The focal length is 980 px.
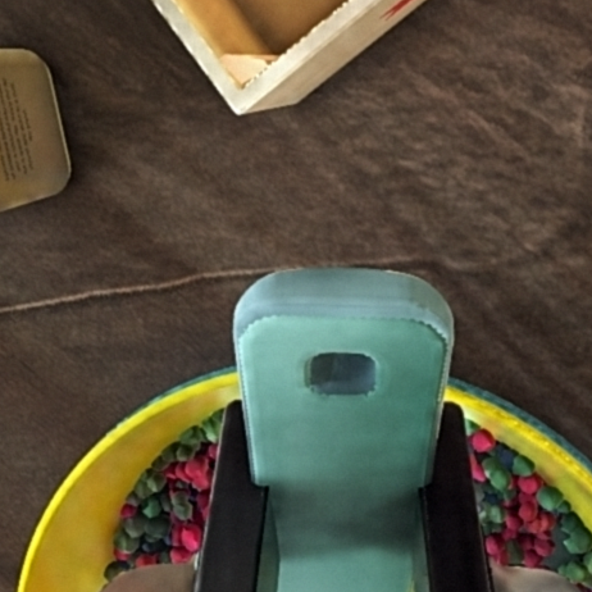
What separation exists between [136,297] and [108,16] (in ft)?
0.276

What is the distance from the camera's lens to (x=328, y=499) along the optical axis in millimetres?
121

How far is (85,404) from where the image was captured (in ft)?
1.066

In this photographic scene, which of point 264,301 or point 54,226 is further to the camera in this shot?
point 54,226

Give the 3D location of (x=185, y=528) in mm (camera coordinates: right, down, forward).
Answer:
(-30, 64, 267)

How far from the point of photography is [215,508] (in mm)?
117

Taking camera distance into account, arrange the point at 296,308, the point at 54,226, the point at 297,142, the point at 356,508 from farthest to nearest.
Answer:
the point at 54,226
the point at 297,142
the point at 356,508
the point at 296,308

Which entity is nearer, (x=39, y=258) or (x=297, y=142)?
(x=297, y=142)

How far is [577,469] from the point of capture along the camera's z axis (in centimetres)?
21.6

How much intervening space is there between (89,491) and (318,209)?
0.343ft

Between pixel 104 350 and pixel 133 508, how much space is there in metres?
0.065

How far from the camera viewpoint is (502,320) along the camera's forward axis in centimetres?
28.9

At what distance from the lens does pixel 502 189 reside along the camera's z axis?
0.918ft

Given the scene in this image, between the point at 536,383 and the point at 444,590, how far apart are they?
193 millimetres

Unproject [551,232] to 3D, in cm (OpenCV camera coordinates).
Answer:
(7.3, -1.8, 28.0)

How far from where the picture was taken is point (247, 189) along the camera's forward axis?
0.296 m

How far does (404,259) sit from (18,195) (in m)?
0.110

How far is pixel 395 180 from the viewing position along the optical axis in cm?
28.6

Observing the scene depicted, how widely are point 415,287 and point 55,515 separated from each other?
18.2cm

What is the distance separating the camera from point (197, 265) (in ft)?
1.001

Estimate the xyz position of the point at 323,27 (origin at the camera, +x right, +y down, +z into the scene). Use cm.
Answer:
(0.6, -5.9, 21.9)

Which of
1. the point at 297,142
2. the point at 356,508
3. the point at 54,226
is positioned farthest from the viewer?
the point at 54,226

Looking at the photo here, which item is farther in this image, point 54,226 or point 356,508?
point 54,226
